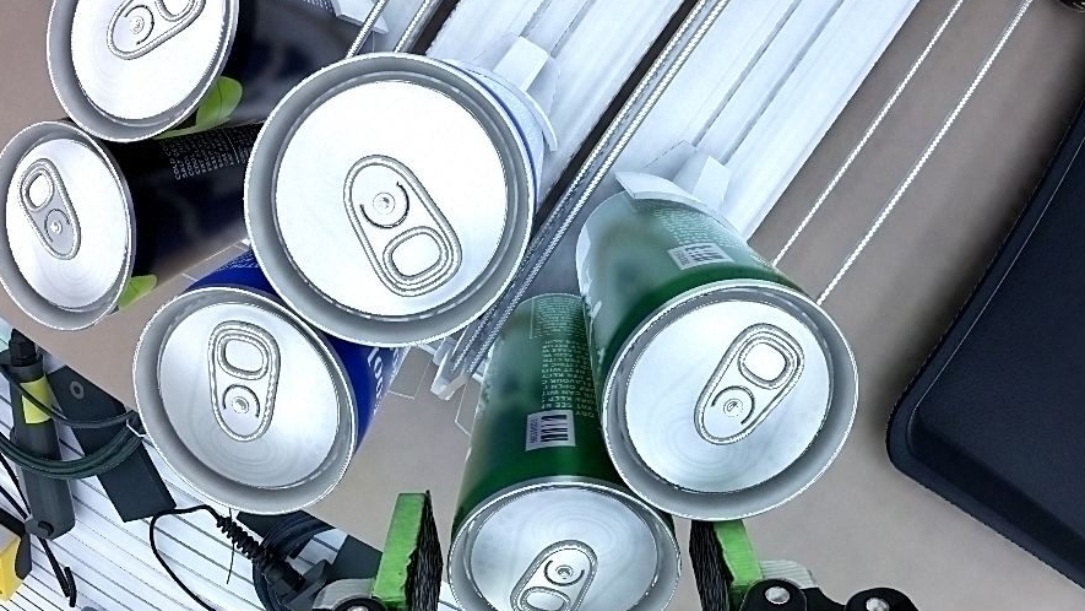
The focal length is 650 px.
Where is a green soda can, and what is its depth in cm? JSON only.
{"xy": [722, 369], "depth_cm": 12.1}
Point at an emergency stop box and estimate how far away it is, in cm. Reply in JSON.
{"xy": [5, 536], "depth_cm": 47.0}
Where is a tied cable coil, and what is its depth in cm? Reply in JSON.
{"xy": [97, 466], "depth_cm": 43.4}
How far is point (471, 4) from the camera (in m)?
0.20
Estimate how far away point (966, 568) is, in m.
0.34
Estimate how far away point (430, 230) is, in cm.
10.8
